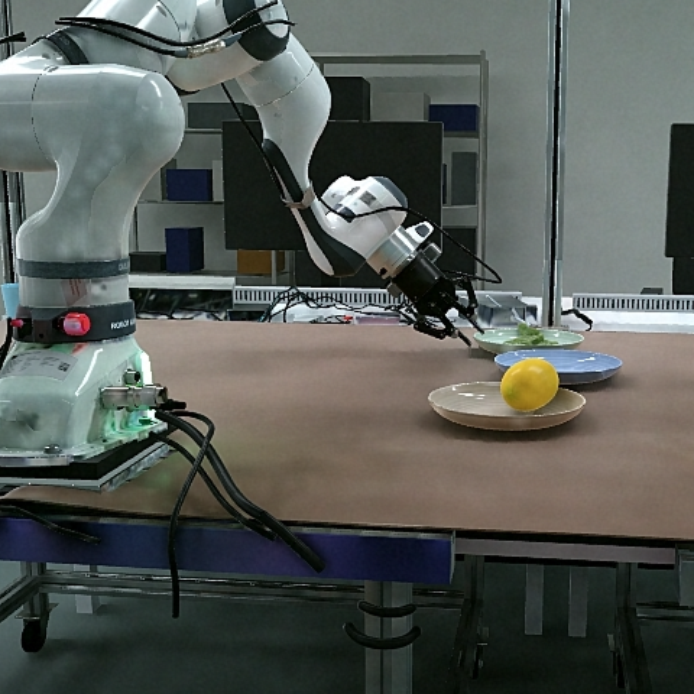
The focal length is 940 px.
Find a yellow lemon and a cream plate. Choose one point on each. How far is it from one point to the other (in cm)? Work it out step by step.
Yellow lemon: at (528, 376), depth: about 119.0 cm
Cream plate: at (473, 402), depth: about 125.2 cm
Gap across the image: about 7.8 cm
Depth gap = 125.2 - 119.0 = 6.2 cm
Total distance = sqrt(gap across the image^2 + depth gap^2) = sqrt(7.8^2 + 6.2^2) = 10.0 cm
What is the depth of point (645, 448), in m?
1.065
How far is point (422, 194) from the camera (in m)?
2.513
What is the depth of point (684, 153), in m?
2.445
